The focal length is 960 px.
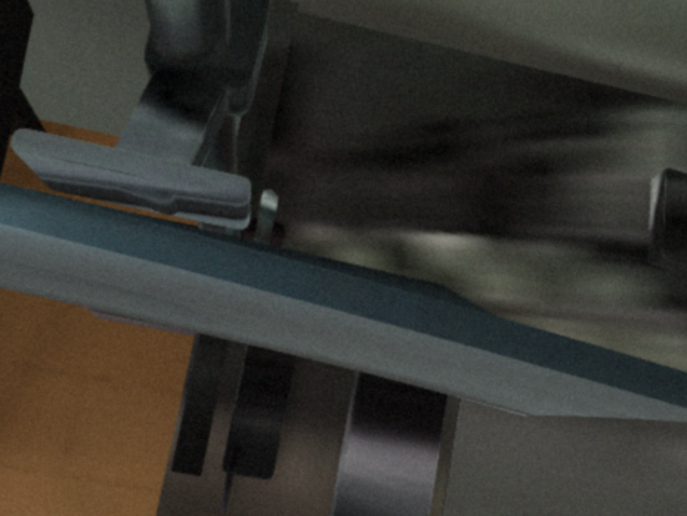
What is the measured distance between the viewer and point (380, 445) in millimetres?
1109

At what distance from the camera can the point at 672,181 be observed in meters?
1.200

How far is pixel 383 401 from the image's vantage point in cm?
112.0

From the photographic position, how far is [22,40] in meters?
1.444

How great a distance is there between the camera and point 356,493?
1095 millimetres

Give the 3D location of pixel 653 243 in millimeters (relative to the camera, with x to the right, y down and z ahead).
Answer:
(399, -19, 1208)

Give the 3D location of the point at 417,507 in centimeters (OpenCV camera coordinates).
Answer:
(8.6, 29.0, 109.8)

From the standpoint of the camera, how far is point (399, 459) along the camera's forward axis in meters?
1.108

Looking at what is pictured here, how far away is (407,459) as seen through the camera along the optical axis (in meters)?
1.109

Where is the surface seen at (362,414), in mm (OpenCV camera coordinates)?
(23, 183, 1114)

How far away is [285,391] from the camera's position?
43.74 inches

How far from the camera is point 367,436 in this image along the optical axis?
110.9 centimetres

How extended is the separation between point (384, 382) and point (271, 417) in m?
0.139
